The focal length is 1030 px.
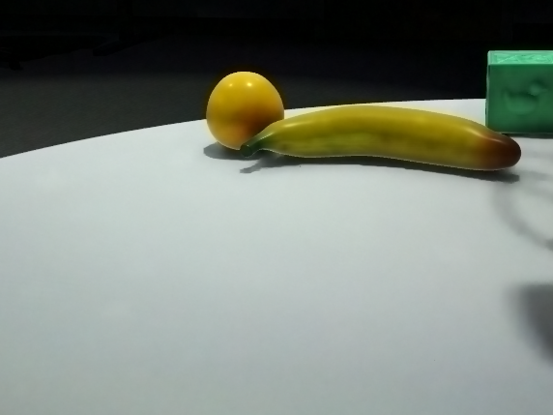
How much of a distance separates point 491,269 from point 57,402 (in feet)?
0.787

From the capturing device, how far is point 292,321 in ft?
1.592

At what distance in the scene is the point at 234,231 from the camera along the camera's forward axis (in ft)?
1.976

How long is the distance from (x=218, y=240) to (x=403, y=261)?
107 mm

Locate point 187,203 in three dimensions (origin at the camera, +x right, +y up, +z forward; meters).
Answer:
(-0.057, 0.002, 0.653)

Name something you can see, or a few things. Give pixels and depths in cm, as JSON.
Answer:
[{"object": "green block", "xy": [522, 109], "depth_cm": 78.0}, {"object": "yellow banana", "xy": [424, 142], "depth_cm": 70.4}]

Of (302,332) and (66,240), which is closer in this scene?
(302,332)

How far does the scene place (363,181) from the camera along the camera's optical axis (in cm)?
68.8

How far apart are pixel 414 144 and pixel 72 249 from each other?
0.253m

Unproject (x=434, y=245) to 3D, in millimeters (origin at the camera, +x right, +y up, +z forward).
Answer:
(86, -21, 575)

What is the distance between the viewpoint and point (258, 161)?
740 millimetres

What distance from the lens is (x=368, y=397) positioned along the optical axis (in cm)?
41.8

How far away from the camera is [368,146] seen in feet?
2.373

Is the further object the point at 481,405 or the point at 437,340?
the point at 437,340

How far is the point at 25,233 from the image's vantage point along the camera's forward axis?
1.991 feet

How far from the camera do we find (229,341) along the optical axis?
0.466 m

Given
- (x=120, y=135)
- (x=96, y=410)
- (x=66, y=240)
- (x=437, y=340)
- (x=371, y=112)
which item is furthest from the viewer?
(x=120, y=135)

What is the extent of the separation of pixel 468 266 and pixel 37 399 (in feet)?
0.785
